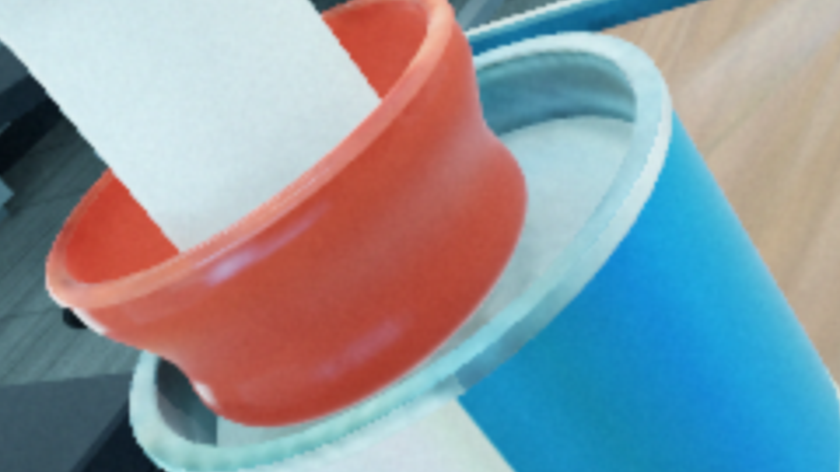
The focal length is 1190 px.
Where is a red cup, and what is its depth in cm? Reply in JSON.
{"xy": [302, 263], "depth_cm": 10.1}
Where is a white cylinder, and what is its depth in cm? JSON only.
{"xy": [239, 57], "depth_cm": 10.5}
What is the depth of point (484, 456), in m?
0.102
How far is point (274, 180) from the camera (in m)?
0.108
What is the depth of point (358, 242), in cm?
10.3
